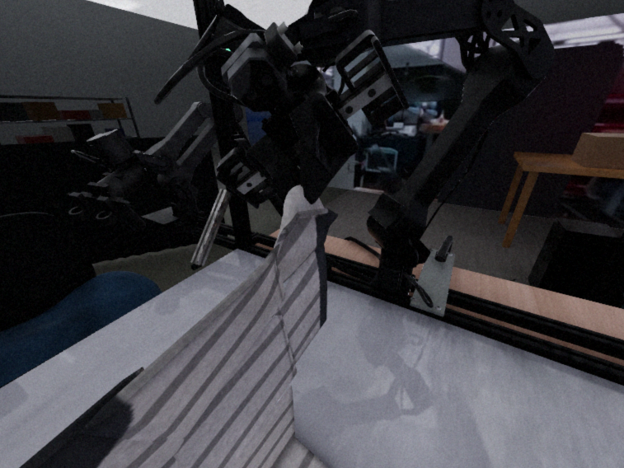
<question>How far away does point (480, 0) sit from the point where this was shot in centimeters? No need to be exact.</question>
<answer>The camera is 27 cm from point (480, 0).</answer>
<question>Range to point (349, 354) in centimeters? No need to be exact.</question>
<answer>Close to 34 cm.</answer>
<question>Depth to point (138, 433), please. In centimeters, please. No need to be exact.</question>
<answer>Looks like 9 cm.</answer>
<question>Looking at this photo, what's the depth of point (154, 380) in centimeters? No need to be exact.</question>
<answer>Approximately 8 cm.</answer>
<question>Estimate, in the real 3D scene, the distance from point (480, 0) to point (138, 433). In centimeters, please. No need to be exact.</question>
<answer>My estimate is 45 cm.</answer>
